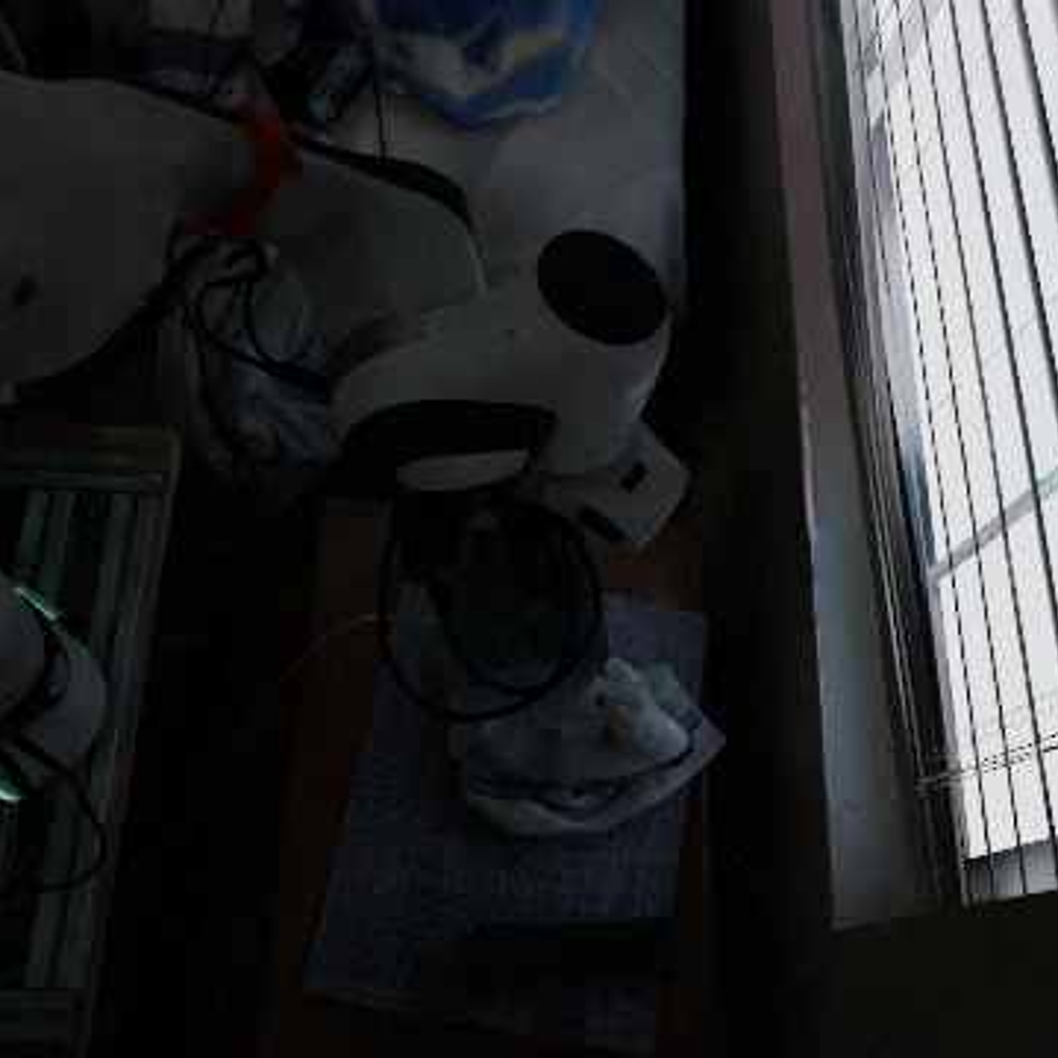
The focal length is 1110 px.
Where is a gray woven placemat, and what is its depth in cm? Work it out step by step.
Location: (389, 941)
Endpoints: (341, 827), (672, 908)
Span in the image = √((672 - 341)² + (908 - 827)²) = 341 px
Real span ≈ 32.9 cm
Distance = focal length · real span / span in the image = 1110 · 32.9 / 341 = 107.1 cm
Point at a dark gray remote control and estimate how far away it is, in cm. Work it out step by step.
Location: (574, 953)
Endpoints: (476, 952), (596, 948)
Span in the image = √((596 - 476)² + (952 - 948)²) = 120 px
Real span ≈ 11.1 cm
Distance = focal length · real span / span in the image = 1110 · 11.1 / 120 = 102.7 cm
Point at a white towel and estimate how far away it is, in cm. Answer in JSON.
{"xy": [512, 803], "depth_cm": 107.8}
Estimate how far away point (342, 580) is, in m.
1.167
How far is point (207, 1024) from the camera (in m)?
1.529
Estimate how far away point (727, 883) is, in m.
1.311
